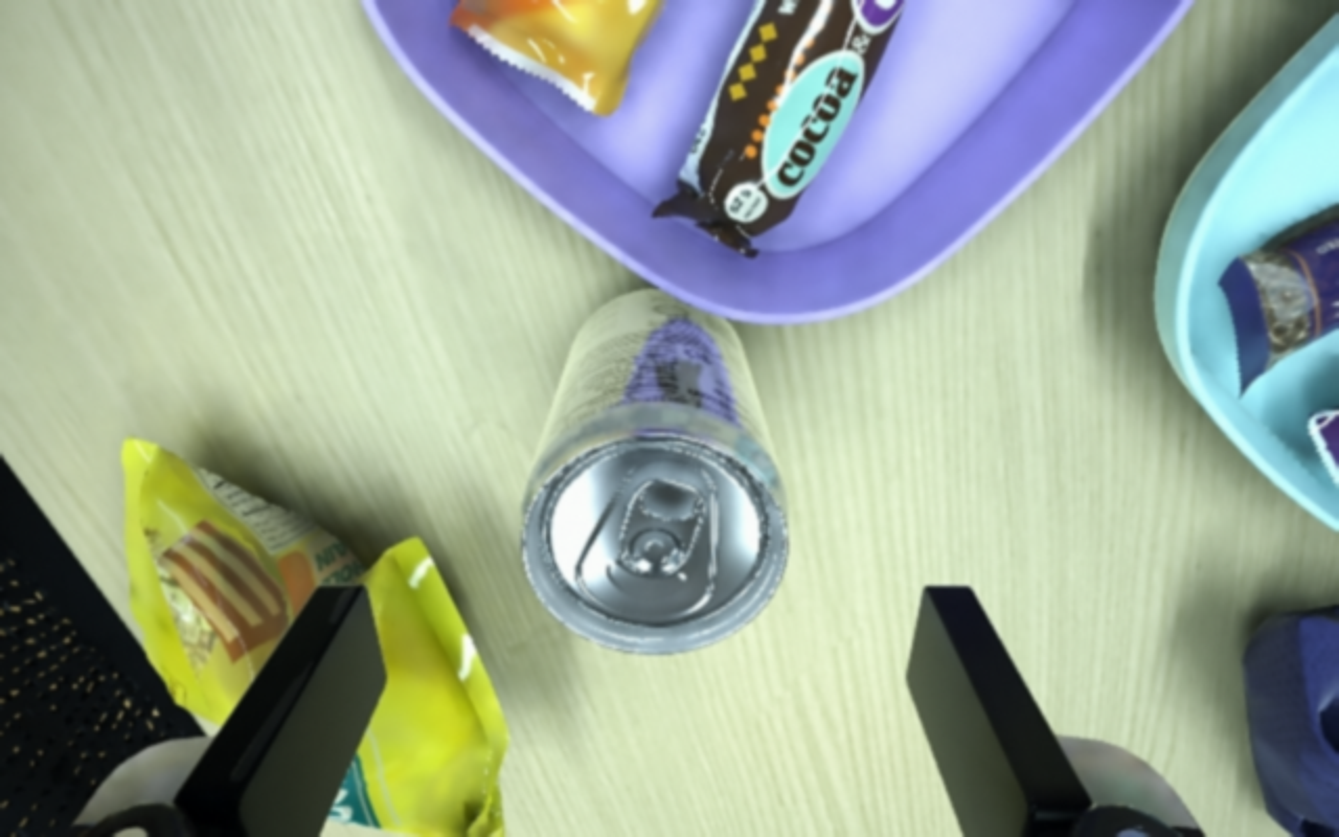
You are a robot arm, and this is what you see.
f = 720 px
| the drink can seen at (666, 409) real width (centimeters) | 5.1 |
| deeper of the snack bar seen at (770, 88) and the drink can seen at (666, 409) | snack bar |
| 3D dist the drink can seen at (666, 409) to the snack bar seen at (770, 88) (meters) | 0.090 |
